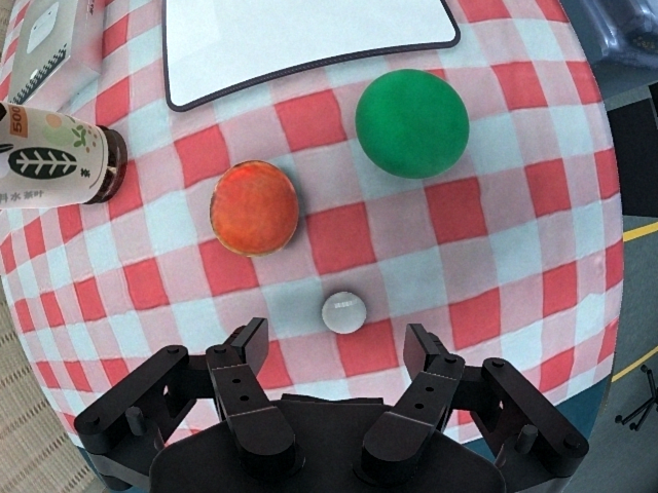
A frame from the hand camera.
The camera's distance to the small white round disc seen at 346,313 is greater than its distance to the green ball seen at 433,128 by 6.5 cm.
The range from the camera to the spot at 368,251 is 18.7 cm.
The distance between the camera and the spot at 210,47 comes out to 17.2 cm.
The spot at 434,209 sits 18.2 cm from the camera.
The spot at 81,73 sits 16.2 cm from the camera.
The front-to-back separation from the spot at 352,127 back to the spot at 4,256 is 2.7 cm.
